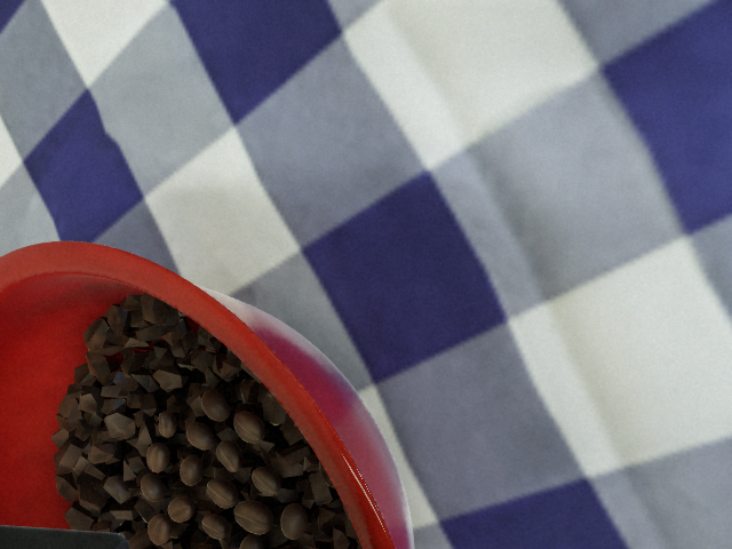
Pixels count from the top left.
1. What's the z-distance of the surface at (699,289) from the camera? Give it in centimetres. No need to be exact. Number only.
14
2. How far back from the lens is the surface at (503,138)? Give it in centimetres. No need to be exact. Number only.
15
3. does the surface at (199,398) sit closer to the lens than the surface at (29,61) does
yep
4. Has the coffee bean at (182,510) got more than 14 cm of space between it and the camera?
yep
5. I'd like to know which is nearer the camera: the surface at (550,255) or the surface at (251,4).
surface at (550,255)
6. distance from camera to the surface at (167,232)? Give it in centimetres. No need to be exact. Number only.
21
